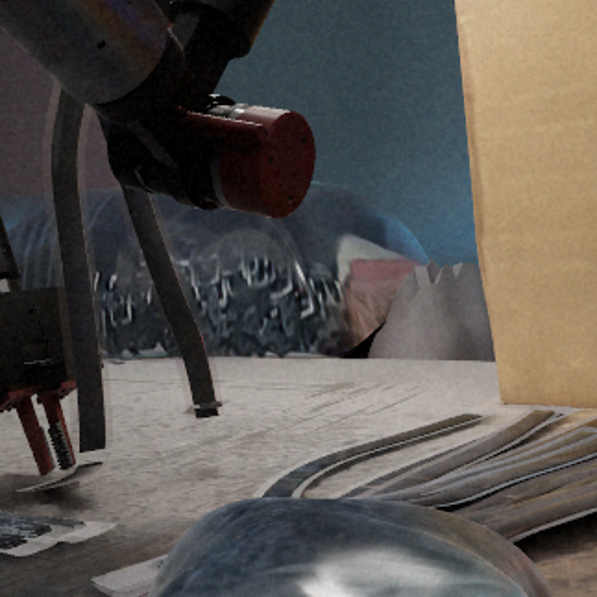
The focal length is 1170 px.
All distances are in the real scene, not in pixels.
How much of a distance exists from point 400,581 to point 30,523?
0.493m

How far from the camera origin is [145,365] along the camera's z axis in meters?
1.875

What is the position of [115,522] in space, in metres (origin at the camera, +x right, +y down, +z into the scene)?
(-0.153, 0.187, 0.967)

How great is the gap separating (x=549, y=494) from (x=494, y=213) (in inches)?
19.49

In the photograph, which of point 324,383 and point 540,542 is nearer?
point 540,542

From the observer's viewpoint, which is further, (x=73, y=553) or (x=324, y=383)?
(x=324, y=383)

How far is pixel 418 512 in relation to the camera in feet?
1.970

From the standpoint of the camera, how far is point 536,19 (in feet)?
4.278

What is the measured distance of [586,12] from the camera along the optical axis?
1277 mm

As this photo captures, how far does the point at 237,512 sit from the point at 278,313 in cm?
124.0

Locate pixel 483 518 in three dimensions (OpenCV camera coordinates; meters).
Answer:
(0.136, 0.162, 0.871)

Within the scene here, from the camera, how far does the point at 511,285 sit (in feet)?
4.493

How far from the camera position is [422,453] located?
117.4 cm

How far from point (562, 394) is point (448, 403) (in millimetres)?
136

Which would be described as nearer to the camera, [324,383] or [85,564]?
[85,564]

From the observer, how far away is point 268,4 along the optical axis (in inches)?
29.96

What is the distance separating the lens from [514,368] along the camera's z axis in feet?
4.529

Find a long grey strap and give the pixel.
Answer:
[170, 302]
